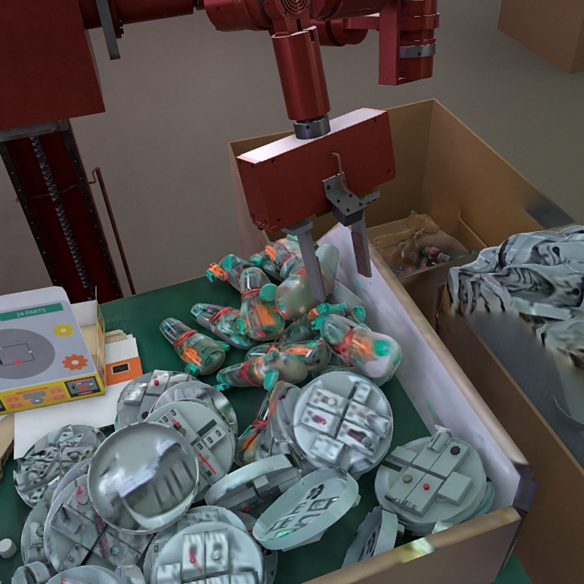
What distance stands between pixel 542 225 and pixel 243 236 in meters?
0.767

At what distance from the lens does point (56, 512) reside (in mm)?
644

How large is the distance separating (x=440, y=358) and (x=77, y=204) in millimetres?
936

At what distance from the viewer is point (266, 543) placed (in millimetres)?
617

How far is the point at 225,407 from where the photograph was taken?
81.3cm

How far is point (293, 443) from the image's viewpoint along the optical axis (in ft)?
2.429

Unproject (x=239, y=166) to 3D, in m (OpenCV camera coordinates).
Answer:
(-0.053, -0.125, 0.642)

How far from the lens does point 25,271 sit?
7.469 ft

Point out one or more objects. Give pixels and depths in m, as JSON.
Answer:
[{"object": "grey round plate", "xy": [155, 474], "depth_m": 0.681}, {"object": "grey round disc", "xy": [458, 474], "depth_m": 0.656}]

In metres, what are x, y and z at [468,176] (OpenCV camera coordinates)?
(0.452, -0.297, 1.652)

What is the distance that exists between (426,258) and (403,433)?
973mm

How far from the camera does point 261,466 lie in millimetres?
681

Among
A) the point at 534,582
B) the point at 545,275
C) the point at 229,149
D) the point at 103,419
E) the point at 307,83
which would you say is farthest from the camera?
the point at 229,149

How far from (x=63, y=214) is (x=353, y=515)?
0.920 m

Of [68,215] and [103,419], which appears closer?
[103,419]

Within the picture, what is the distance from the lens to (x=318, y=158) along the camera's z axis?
2.113ft

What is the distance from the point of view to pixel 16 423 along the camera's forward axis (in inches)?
33.03

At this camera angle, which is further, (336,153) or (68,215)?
(68,215)
